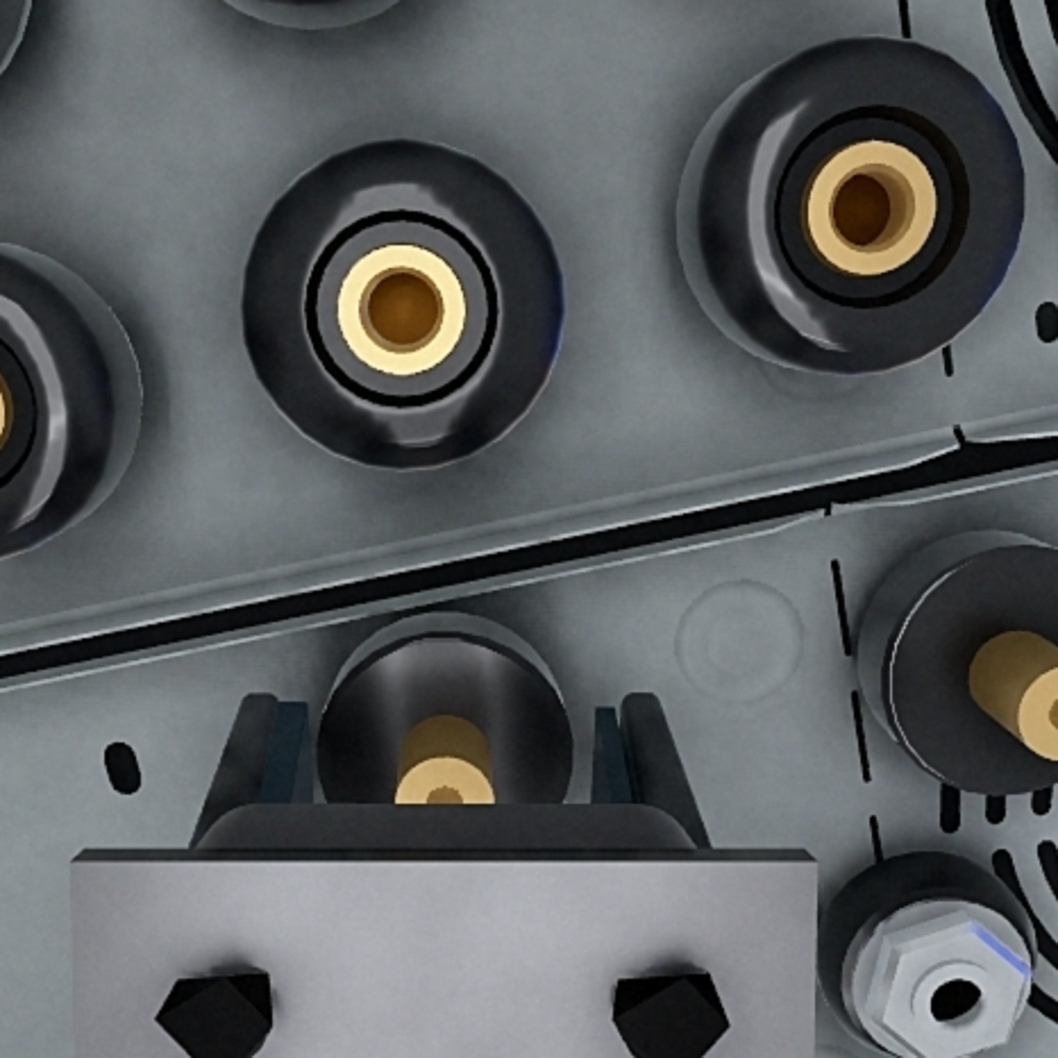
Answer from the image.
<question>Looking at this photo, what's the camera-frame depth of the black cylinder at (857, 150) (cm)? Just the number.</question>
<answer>13.1</answer>
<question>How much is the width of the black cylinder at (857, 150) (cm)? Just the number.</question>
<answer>3.2</answer>
